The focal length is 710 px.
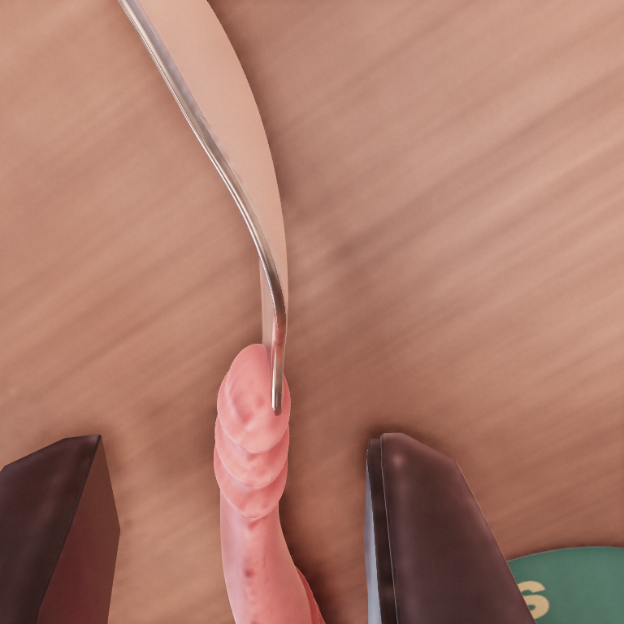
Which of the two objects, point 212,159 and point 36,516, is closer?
point 212,159

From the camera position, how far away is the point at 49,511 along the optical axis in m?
0.085

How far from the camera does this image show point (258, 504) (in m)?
0.082

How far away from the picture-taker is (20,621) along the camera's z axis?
73 millimetres

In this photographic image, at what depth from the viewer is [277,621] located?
0.095m

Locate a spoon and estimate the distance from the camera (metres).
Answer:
(247,495), 0.083 metres

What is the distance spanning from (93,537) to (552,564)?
0.075m

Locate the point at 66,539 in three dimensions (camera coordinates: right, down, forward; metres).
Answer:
(-0.029, 0.026, 0.083)

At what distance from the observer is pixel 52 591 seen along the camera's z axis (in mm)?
79

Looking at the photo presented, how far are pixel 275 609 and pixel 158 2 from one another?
0.075 m

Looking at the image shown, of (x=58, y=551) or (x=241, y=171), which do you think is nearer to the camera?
(x=241, y=171)

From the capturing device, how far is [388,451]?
0.095 meters

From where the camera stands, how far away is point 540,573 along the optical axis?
0.119 meters

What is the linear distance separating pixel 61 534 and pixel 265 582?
1.02 inches

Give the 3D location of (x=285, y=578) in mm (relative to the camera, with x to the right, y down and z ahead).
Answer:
(-4, 37, 98)

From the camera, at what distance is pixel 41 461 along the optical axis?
0.305ft

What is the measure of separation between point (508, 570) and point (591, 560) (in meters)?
0.050
